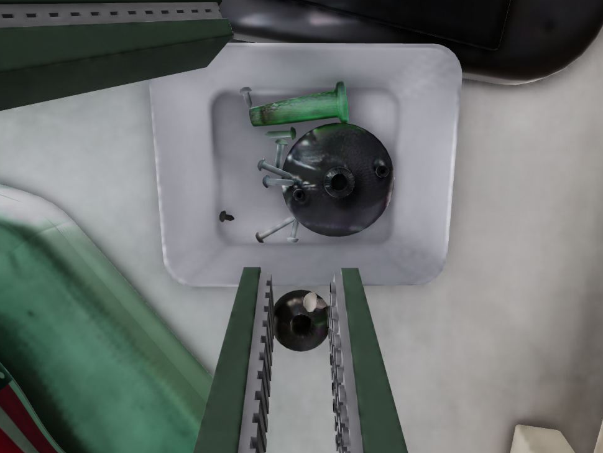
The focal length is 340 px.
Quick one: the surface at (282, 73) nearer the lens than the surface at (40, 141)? Yes.
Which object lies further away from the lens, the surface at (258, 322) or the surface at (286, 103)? The surface at (286, 103).
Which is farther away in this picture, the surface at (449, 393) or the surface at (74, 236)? The surface at (449, 393).
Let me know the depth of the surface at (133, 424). 15.4cm.
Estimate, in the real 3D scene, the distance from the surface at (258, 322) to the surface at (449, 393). 15.5cm.
